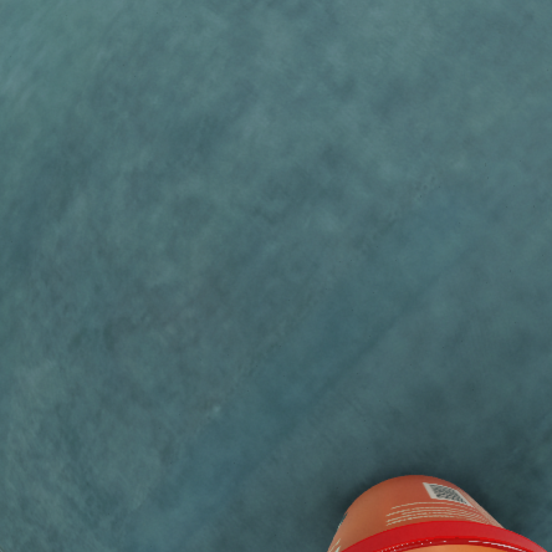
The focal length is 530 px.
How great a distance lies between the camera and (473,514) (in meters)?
0.178

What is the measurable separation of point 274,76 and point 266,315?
135 mm

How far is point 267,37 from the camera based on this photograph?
0.961 ft

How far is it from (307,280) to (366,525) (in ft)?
0.426

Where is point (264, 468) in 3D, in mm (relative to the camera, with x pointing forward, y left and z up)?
(268, 8, -101)

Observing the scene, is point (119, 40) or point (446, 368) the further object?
point (119, 40)

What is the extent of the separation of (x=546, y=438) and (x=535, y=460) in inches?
0.54

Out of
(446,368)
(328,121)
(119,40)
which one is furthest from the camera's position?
(119,40)

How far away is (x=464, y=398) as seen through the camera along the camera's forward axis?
0.833 feet

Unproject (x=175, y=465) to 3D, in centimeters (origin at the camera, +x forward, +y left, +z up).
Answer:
(27.7, 5.8, -10.2)

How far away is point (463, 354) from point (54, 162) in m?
0.265

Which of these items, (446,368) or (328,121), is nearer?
(446,368)

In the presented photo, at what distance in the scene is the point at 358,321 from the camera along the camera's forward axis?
267 millimetres

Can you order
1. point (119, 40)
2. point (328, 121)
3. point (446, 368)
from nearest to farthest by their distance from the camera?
point (446, 368)
point (328, 121)
point (119, 40)

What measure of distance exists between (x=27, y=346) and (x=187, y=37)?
0.673 feet

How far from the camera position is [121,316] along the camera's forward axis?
290mm

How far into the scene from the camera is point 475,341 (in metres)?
0.256

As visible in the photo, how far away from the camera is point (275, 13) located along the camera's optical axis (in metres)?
0.294

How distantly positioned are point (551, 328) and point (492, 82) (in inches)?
5.57

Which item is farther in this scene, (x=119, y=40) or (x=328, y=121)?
(x=119, y=40)

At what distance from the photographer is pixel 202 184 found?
289 mm

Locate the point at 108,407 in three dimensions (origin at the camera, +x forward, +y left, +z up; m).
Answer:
(0.287, 0.097, -0.070)

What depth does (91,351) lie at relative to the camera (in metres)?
0.292
